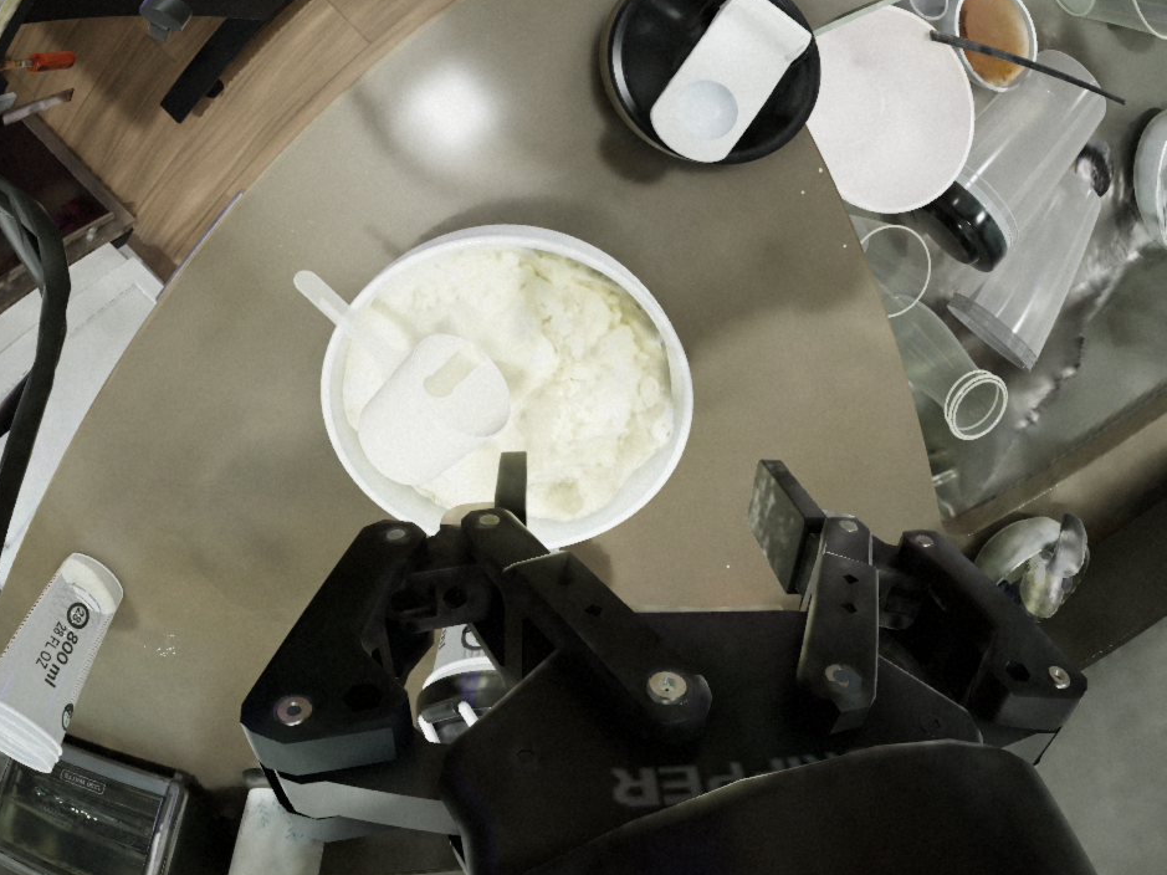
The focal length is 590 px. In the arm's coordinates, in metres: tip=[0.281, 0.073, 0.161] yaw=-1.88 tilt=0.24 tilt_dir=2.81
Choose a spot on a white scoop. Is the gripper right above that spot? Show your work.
White scoop: at (481, 410)
Spot straight below the gripper: (609, 334)
Error right in the image ~ -0.054 m
Error up in the image ~ -0.028 m
Image right, in the arm's axes = (cos(yaw), sin(yaw)) = (cos(-1.88), sin(-1.88)) = (-0.304, -0.953)
Image up, in the arm's axes = (-sin(yaw), cos(yaw)) = (0.953, -0.304)
Move = error right * image right + error up * image up = -0.054 * (-0.304, -0.953) + (-0.028) * (0.953, -0.304) = (-0.010, 0.060) m
Target = tip + move = (0.281, 0.073) + (-0.010, 0.060) = (0.271, 0.133) m
Length of the move = sqrt((-0.010)**2 + 0.060**2) = 0.061 m
Lined up (within 0.02 m)? 0.061 >= 0.02, so no
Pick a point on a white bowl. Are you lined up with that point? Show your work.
White bowl: at (590, 527)
Spot straight below the gripper: (609, 334)
Error right in the image ~ -0.002 m
Error up in the image ~ -0.100 m
Image right, in the arm's axes = (cos(yaw), sin(yaw)) = (cos(-1.88), sin(-1.88)) = (-0.304, -0.953)
Image up, in the arm's axes = (-sin(yaw), cos(yaw)) = (0.953, -0.304)
Move = error right * image right + error up * image up = -0.002 * (-0.304, -0.953) + (-0.100) * (0.953, -0.304) = (-0.095, 0.032) m
Target = tip + move = (0.281, 0.073) + (-0.095, 0.032) = (0.186, 0.105) m
Length of the move = sqrt((-0.095)**2 + 0.032**2) = 0.100 m
Lined up (within 0.02 m)? 0.100 >= 0.02, so no
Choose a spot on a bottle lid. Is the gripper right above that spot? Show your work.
Bottle lid: at (699, 92)
Spot straight below the gripper: (609, 334)
Error right in the image ~ 0.029 m
Error up in the image ~ 0.105 m
Image right, in the arm's axes = (cos(yaw), sin(yaw)) = (cos(-1.88), sin(-1.88)) = (-0.304, -0.953)
Image up, in the arm's axes = (-sin(yaw), cos(yaw)) = (0.953, -0.304)
Move = error right * image right + error up * image up = 0.029 * (-0.304, -0.953) + 0.105 * (0.953, -0.304) = (0.091, -0.060) m
Target = tip + move = (0.281, 0.073) + (0.091, -0.060) = (0.372, 0.013) m
Length of the move = sqrt(0.091**2 + (-0.060)**2) = 0.109 m
Lined up (within 0.02 m)? 0.109 >= 0.02, so no
